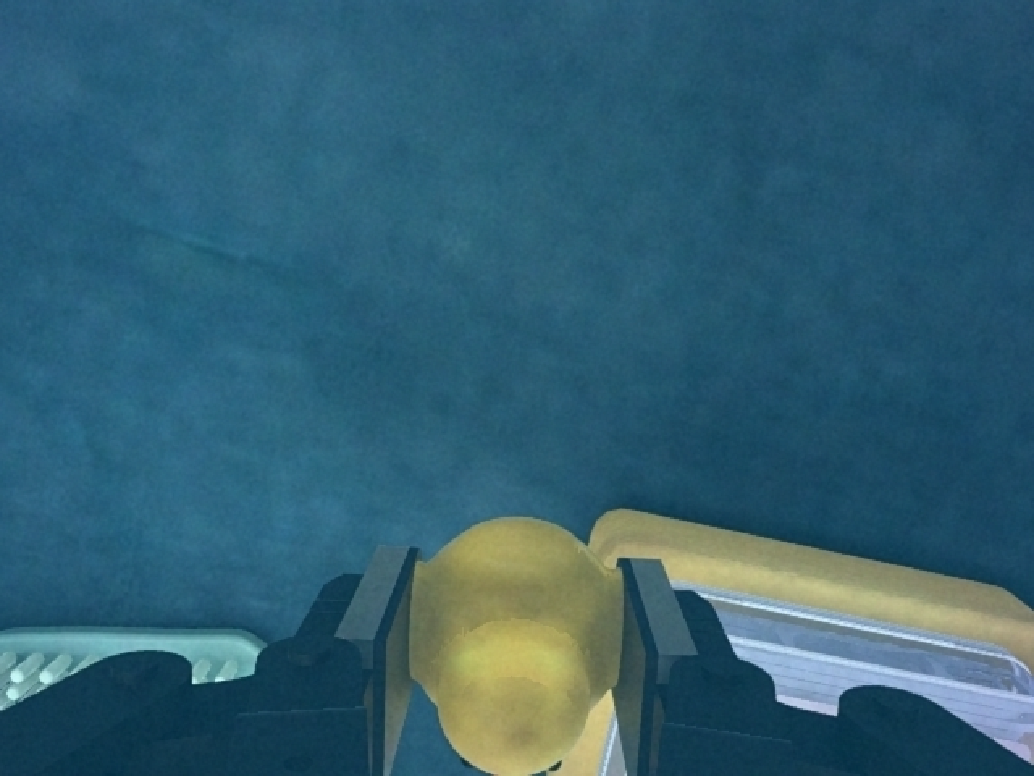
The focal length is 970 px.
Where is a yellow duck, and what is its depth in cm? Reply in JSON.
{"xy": [529, 629], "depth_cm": 13.8}
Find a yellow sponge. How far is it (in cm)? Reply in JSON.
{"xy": [661, 539], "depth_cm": 22.3}
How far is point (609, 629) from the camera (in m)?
0.145
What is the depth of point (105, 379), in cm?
24.0
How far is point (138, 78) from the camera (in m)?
0.227
